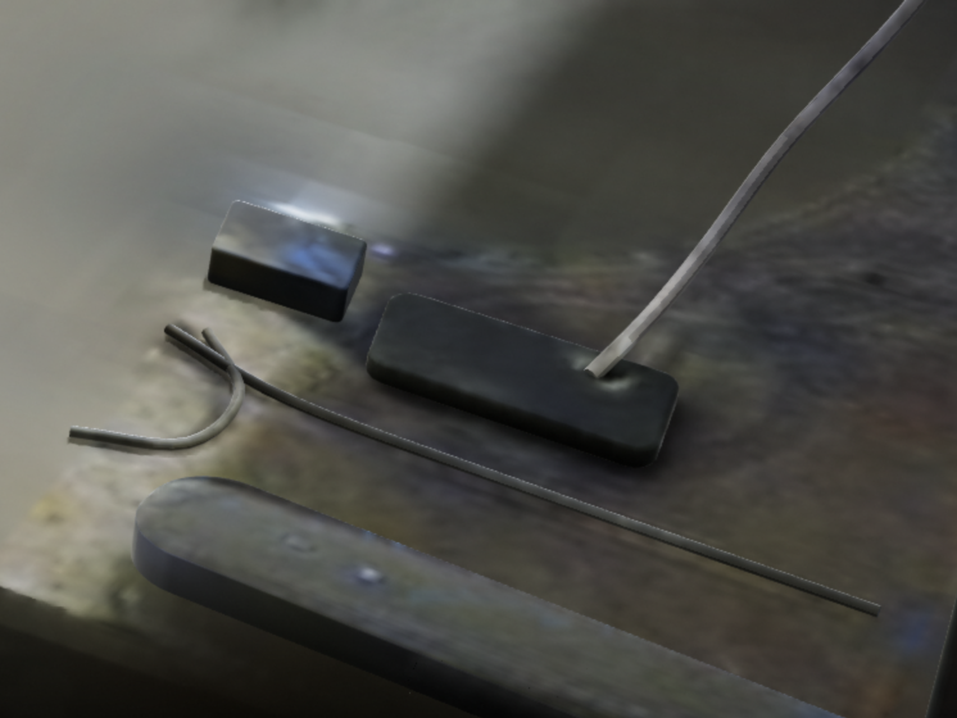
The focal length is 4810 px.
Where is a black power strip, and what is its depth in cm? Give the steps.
Position in the image: (411, 362)
Endpoints: (377, 329), (668, 426)
Size in the image = √((668 − 377)² + (426 − 329)²) = 307 px
Real size ≈ 14.8 cm
Depth = focal length × real size ÷ size in the image = 4810 × 14.8 ÷ 307 = 231.9 cm
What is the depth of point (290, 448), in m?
2.214
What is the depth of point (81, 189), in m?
2.391
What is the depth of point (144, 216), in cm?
237.7
